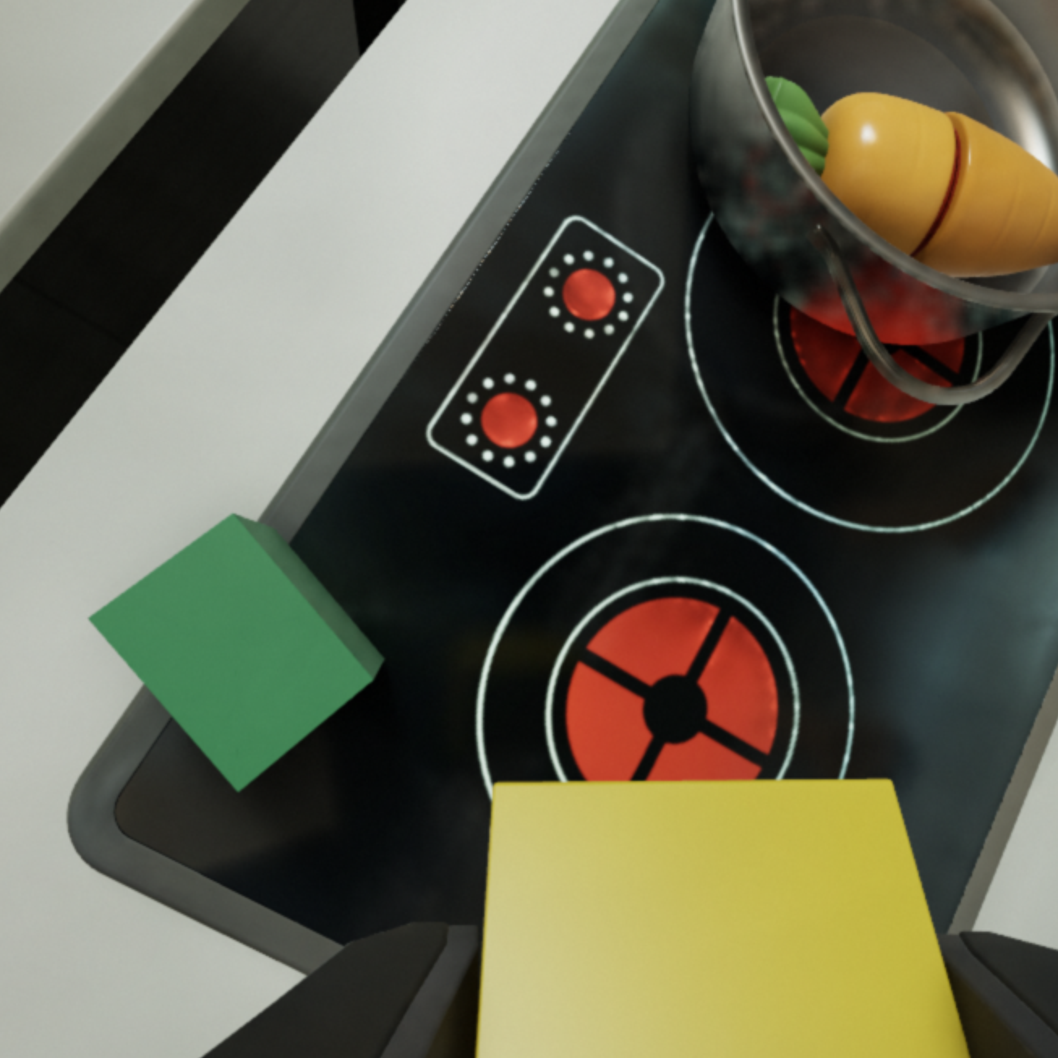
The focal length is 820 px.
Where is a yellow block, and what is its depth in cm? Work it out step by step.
Location: (658, 922)
Endpoints: (478, 1021), (957, 1010)
Span in pixels = √((957 − 478)² + (1021 − 1010)²) = 479 px
True span ≈ 4.0 cm
Distance = focal length × true span / span in pixels = 820 × 4.0 / 479 = 6.8 cm
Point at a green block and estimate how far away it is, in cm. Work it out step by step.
Location: (216, 642)
Endpoints: (169, 559), (312, 729)
Span in pixels = √((312 − 169)² + (729 − 559)²) = 222 px
True span ≈ 3.7 cm
Distance = focal length × true span / span in pixels = 820 × 3.7 / 222 = 13.7 cm
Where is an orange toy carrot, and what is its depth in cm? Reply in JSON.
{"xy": [995, 191], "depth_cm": 18.4}
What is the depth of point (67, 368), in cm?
67.3
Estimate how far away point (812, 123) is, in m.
0.183
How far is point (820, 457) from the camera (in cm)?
20.8
